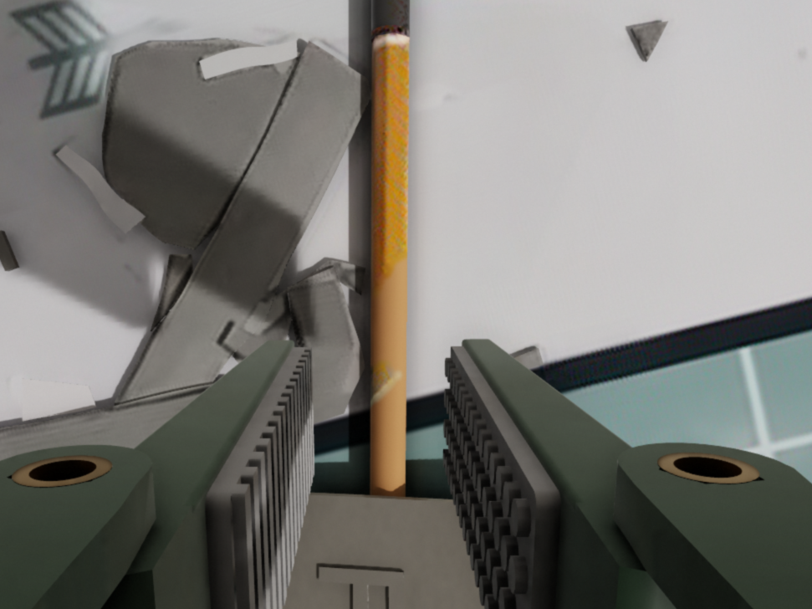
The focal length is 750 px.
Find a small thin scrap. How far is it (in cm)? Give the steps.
Position in the image: (117, 214)
Edge pixels: (59, 151), (135, 225)
Span in pixels = sqrt((135 - 59)^2 + (225 - 151)^2) = 106 px
Physical span ≈ 2.2 cm
Distance = focal length * physical span / span in pixels = 750 * 2.2 / 106 = 15.6 cm
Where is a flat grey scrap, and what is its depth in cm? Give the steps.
Position in the image: (186, 193)
Edge pixels: (170, 244), (211, 40)
Span in pixels = sqrt((211 - 170)^2 + (244 - 40)^2) = 208 px
Physical span ≈ 4.3 cm
Distance = focal length * physical span / span in pixels = 750 * 4.3 / 208 = 15.5 cm
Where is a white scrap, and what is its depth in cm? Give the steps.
Position in the image: (62, 394)
Edge pixels: (22, 399), (93, 398)
Span in pixels = sqrt((93 - 22)^2 + (399 - 398)^2) = 71 px
Physical span ≈ 1.6 cm
Distance = focal length * physical span / span in pixels = 750 * 1.6 / 71 = 16.9 cm
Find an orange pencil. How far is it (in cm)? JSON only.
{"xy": [386, 407], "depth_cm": 15.8}
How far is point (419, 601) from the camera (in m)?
0.159
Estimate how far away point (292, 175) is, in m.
0.159
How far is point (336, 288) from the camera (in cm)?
16.1
